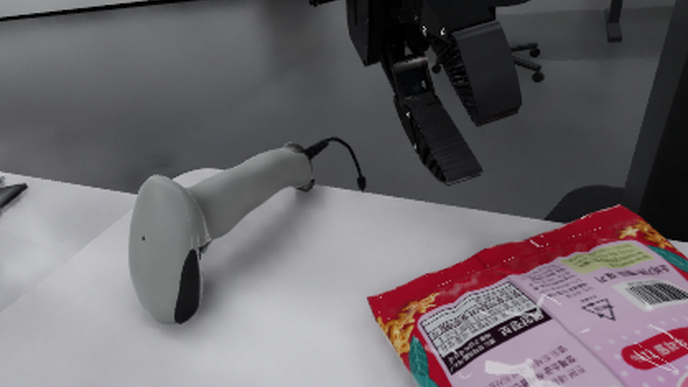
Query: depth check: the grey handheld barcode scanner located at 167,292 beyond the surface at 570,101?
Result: no
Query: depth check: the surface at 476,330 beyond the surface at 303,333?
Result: no
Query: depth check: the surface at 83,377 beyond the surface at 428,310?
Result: yes
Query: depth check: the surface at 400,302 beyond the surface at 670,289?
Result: yes
